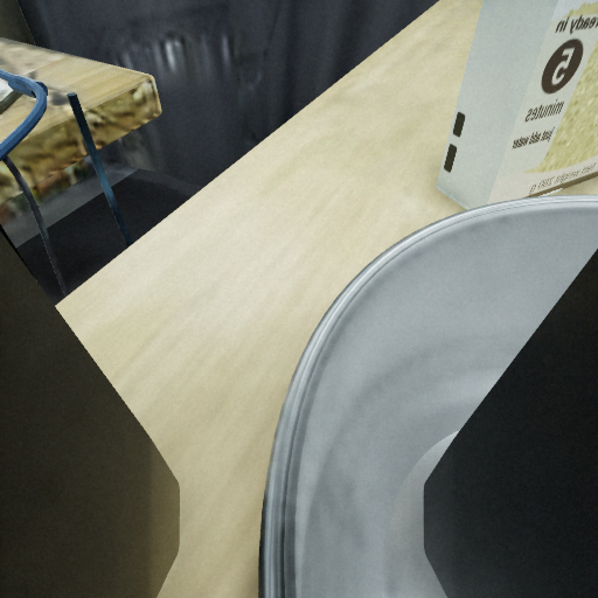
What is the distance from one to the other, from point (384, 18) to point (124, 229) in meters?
0.834

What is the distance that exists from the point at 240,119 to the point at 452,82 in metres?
1.144

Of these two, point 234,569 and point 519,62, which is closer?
point 234,569

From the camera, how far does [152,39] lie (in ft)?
4.019

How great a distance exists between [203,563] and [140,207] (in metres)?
1.616

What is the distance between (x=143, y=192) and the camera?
1611 millimetres

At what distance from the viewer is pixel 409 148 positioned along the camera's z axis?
0.691ft

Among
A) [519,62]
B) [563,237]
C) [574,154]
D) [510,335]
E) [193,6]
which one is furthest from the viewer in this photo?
[193,6]

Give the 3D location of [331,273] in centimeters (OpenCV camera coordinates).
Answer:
(1.2, -0.9, 14.6)

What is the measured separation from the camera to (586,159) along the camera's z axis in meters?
0.177

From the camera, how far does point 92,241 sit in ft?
4.597

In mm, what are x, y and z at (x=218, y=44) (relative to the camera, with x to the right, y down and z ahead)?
(-229, -727, 1165)

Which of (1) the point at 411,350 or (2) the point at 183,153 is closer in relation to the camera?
(1) the point at 411,350

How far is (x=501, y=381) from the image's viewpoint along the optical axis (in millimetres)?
45

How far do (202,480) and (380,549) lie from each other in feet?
0.140

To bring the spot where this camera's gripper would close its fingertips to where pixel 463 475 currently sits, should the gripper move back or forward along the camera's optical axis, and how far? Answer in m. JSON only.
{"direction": "back", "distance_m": 0.017}

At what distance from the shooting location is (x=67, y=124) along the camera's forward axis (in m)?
0.391

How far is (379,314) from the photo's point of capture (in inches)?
2.89

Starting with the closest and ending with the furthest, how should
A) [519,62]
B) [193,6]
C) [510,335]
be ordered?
[510,335] → [519,62] → [193,6]

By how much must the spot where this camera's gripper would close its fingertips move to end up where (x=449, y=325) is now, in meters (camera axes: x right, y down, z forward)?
(0.036, -0.031, 0.028)

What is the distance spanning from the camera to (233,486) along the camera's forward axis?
96mm

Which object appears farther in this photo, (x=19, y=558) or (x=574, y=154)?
(x=574, y=154)

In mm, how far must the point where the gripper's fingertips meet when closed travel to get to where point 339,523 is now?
21

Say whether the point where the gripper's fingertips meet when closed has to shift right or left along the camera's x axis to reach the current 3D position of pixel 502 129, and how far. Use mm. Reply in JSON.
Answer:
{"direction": "right", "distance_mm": 72}

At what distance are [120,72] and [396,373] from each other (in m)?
0.521

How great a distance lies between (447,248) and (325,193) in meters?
0.113

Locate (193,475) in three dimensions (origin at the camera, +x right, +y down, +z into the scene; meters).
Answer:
(-0.025, 0.043, 0.098)
